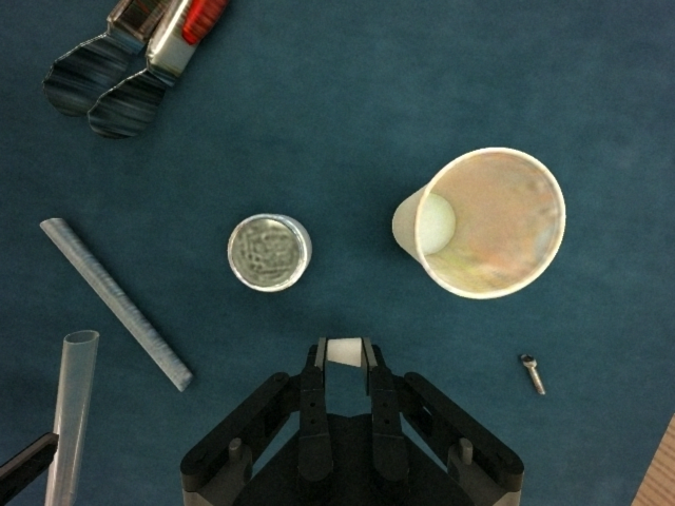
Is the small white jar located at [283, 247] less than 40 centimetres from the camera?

yes

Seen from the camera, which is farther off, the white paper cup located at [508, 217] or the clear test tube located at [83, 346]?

the clear test tube

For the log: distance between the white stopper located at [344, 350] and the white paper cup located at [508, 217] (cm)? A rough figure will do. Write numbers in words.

fourteen centimetres

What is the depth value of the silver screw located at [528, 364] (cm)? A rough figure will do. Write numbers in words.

twenty centimetres

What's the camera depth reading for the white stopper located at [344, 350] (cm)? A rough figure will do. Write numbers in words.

seventeen centimetres

